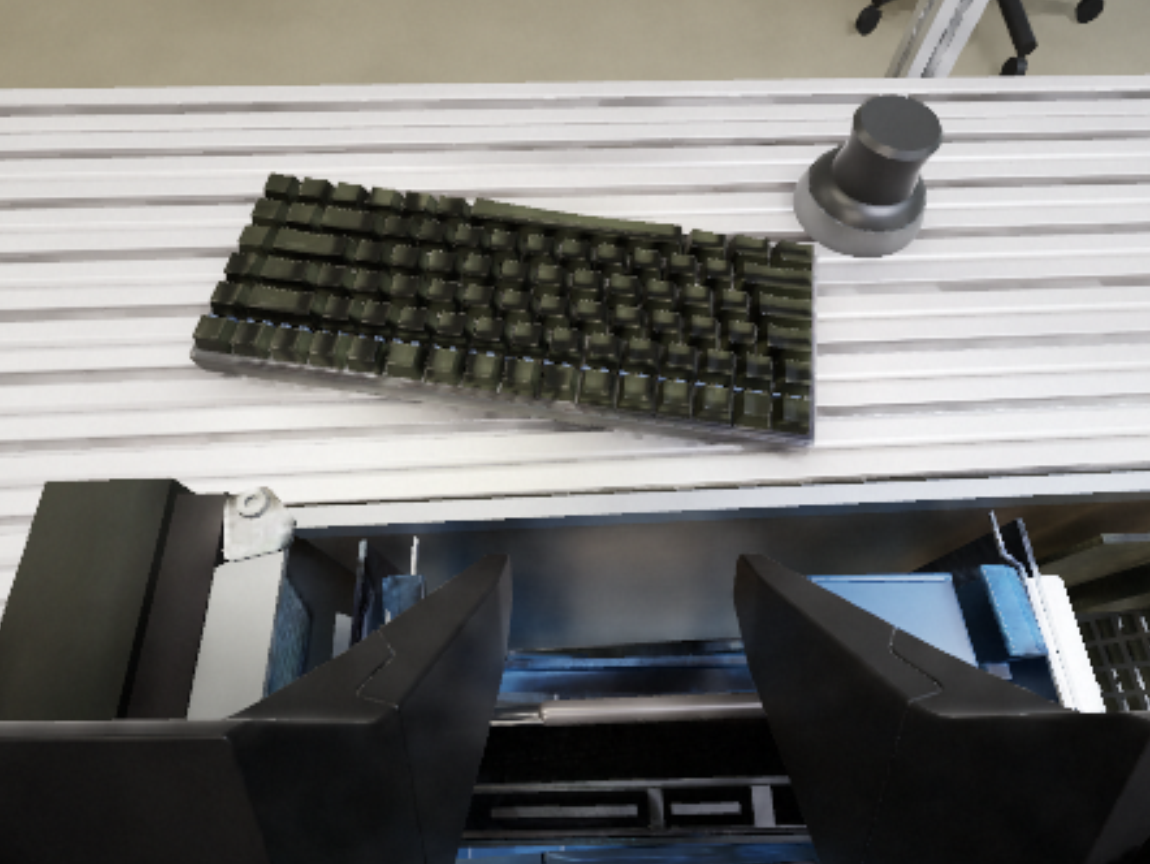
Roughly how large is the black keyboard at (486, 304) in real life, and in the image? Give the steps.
Real span ≈ 30.1 cm
Edge pixels: (226, 267), (816, 351)
Span in pixels = √((816 − 226)² + (351 − 267)²) = 596 px
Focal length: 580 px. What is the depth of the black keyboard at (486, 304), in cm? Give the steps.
Depth = focal length × real span / span in pixels = 580 × 30.1 / 596 = 29.3 cm
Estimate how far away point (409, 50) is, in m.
1.391
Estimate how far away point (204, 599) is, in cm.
9.1
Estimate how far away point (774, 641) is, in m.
0.092
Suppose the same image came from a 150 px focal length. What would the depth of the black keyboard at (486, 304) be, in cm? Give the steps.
Depth = focal length × real span / span in pixels = 150 × 30.1 / 596 = 7.6 cm
